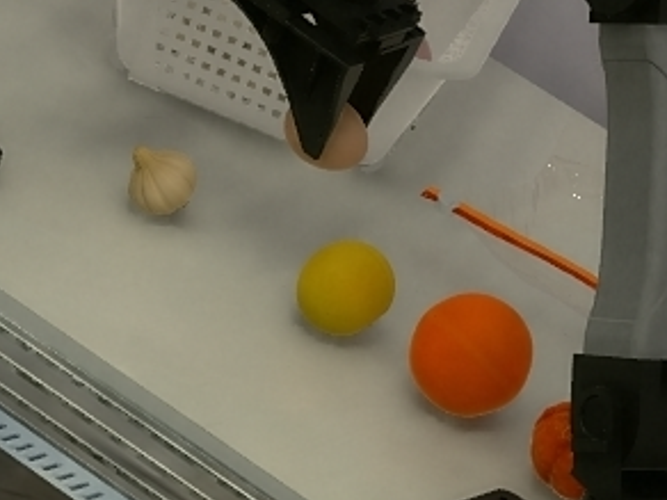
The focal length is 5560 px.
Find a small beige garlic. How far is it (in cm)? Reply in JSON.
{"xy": [165, 188], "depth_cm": 355.1}
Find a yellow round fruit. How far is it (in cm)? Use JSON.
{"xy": [336, 293], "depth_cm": 347.1}
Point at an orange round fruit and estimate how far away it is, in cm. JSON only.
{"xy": [457, 366], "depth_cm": 341.9}
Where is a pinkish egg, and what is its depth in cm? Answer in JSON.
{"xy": [343, 135], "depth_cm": 350.4}
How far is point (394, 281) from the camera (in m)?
3.492
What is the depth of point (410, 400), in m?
3.459
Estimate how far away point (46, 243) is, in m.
3.488
